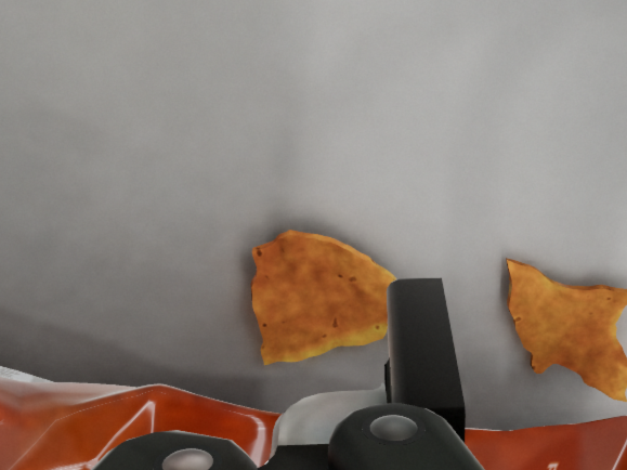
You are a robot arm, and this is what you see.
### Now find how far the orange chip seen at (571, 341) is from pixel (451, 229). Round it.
1 inch

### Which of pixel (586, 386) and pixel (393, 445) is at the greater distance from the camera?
pixel (586, 386)

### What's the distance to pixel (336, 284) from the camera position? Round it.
8 inches

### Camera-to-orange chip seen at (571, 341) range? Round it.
8 inches

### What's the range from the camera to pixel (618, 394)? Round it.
8 inches

